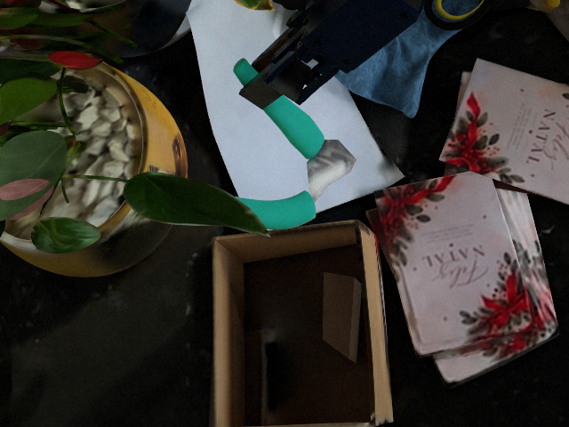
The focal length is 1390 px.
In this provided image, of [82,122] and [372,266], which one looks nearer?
[82,122]

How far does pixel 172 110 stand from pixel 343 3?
368 millimetres

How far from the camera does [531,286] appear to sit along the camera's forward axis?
3.900ft

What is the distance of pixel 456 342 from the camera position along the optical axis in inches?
46.53

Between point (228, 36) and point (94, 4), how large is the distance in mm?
132

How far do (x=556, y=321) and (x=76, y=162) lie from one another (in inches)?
16.74

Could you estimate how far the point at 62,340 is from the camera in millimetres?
1188

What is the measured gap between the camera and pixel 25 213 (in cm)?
87.4

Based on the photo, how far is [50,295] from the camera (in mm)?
1198

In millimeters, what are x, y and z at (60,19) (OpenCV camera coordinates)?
(-153, -132, 942)

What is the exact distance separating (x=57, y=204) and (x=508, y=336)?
1.303ft

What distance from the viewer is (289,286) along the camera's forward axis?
1.243 m

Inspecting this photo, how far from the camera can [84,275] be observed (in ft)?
3.761

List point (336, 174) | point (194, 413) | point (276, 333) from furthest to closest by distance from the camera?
point (276, 333), point (194, 413), point (336, 174)

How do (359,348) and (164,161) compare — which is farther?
(359,348)

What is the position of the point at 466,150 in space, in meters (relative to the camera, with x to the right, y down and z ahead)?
(0.161, -0.055, 1.226)

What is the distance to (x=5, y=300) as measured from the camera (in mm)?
1205

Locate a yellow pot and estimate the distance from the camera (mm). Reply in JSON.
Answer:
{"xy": [100, 138], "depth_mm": 1088}
